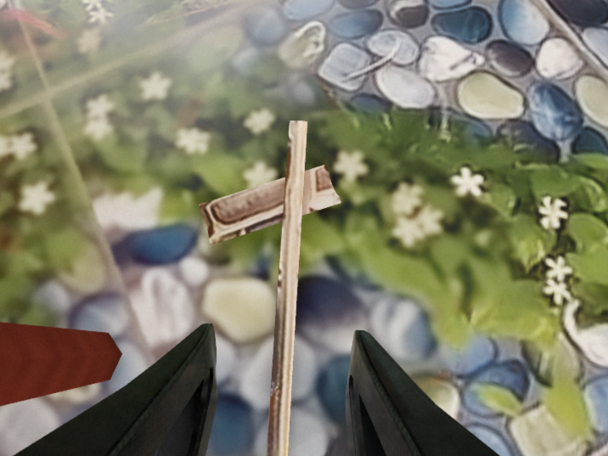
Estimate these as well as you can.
How far from the small brown offcut seen at (243, 210) is the spot at (199, 360) in centimeters? Roughly is fine. Reply in plain English.
=> That's roughly 16cm.
Check which of the small brown offcut seen at (243, 210) and the spot at (180, 425) is farther from the camera. Reply in plain English.
=> It would be the small brown offcut seen at (243, 210).
How far does the camera sit from the spot at (277, 314) in centimeters? Roughly is fine. Reply in plain English.
=> Estimated at 20cm.
Out of the spot at (398, 435) and the spot at (212, 220), which one is the farther away? Reply in plain English.
=> The spot at (212, 220) is more distant.
